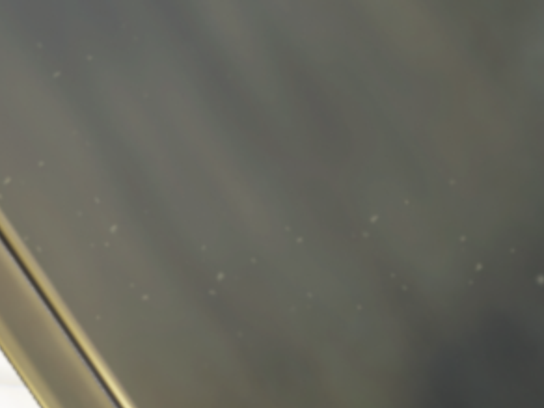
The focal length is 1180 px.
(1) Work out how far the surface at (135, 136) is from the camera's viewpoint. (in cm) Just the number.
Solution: 29.6
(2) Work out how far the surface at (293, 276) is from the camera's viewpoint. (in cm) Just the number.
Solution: 29.2
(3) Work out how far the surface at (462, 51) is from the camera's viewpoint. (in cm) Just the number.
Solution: 29.4
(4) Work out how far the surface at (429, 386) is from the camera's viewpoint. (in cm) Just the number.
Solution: 28.9
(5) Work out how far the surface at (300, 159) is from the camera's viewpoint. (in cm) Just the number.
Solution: 29.4
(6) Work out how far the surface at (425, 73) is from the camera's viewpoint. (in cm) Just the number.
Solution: 29.4
